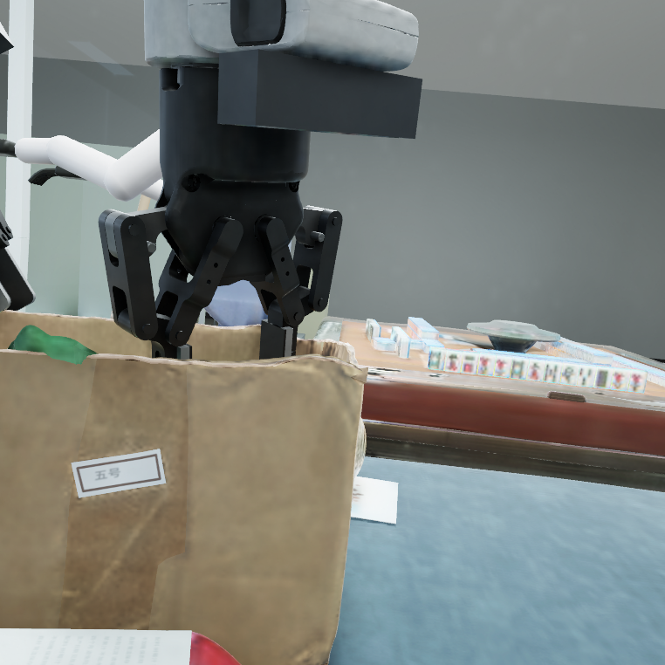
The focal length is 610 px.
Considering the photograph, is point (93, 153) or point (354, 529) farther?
point (93, 153)

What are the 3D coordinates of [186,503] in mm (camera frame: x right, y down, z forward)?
(-67, 78, 272)

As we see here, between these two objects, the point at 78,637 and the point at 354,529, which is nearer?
the point at 78,637

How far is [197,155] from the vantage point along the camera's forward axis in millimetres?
273

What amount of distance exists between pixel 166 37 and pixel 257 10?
5.1 centimetres

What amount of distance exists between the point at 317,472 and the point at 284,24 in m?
0.186

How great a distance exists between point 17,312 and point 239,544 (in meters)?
0.209

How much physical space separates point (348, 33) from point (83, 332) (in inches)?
9.72

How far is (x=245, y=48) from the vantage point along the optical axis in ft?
0.781

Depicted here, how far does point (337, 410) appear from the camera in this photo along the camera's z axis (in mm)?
279

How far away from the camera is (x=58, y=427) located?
253mm

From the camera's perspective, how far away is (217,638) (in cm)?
28.3

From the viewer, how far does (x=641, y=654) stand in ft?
1.163

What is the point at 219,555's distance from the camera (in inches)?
10.95

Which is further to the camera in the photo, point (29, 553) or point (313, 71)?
point (29, 553)

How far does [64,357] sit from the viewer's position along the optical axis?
248mm

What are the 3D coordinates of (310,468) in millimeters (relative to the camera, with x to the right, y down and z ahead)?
(-11, 63, 279)
